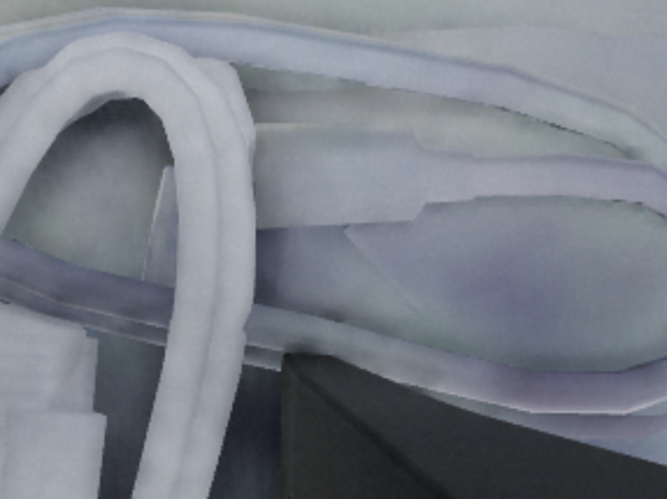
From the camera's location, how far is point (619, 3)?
0.10 meters

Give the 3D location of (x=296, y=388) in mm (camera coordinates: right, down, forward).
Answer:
(-3, 10, 85)

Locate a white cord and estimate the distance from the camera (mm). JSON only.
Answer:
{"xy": [22, 451], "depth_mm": 93}

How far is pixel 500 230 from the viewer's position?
9.7 centimetres

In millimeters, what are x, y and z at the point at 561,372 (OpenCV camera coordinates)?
(17, 10, 98)

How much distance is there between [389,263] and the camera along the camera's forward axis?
0.317 ft

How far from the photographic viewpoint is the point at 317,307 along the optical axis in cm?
9.6

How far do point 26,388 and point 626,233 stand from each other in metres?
0.05

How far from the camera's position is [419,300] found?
0.10 metres

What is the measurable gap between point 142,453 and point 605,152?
0.04 m

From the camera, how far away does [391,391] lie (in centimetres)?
7.6

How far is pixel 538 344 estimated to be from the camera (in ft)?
0.33

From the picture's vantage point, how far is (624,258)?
0.10 metres

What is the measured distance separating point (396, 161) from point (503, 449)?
0.04 metres
